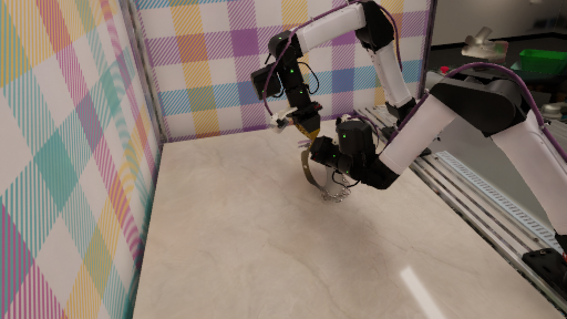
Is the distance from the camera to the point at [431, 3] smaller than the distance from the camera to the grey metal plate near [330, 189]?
no
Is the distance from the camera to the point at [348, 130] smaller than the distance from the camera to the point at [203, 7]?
yes
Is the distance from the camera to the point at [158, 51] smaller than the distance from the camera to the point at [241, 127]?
yes
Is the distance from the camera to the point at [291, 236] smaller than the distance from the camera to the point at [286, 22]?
yes
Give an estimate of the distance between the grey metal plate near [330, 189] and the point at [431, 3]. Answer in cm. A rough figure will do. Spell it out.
eighty-four centimetres
